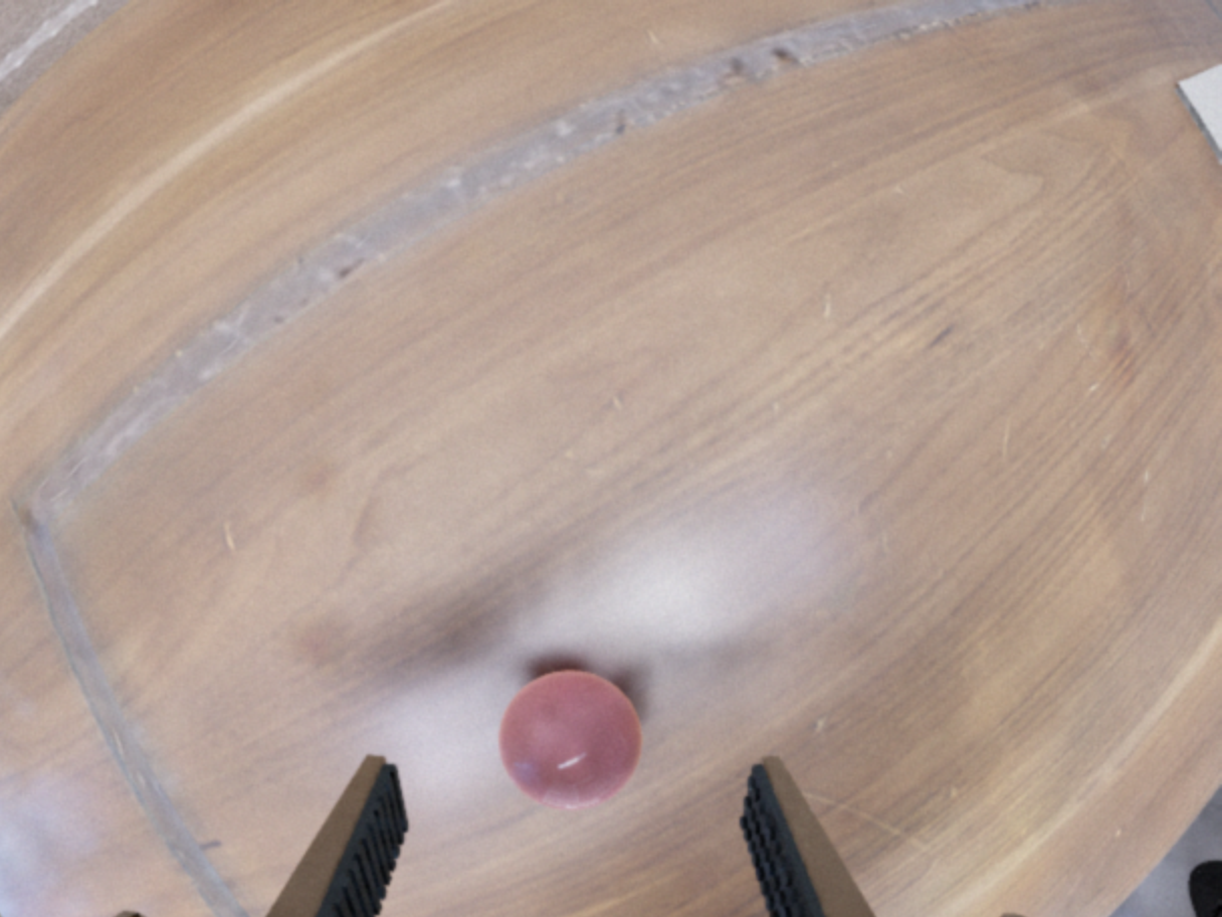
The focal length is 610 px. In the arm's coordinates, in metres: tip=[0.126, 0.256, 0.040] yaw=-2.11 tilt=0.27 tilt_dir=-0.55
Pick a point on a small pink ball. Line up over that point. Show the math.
Small pink ball: pixel (581, 753)
Where the gripper would land: (573, 745)
Offset right in the picture ≈ 0.002 m
Offset up in the picture ≈ -0.002 m
Picture right, in the arm's axes = (cos(yaw), sin(yaw)) = (cos(-2.11), sin(-2.11)) = (-0.513, -0.858)
Picture up, in the arm's axes = (-sin(yaw), cos(yaw)) = (0.858, -0.513)
Move = offset right × picture right + offset up × picture up = 0.002 × (-0.513, -0.858) + (-0.002) × (0.858, -0.513) = (-0.003, -0.001) m
Target = tip + move = (0.126, 0.256) + (-0.003, -0.001) = (0.123, 0.255) m
Length of the move = √((-0.003)² + (-0.001)²) = 0.003 m
Lined up already (within 0.02 m)? 0.003 < 0.02, so yes
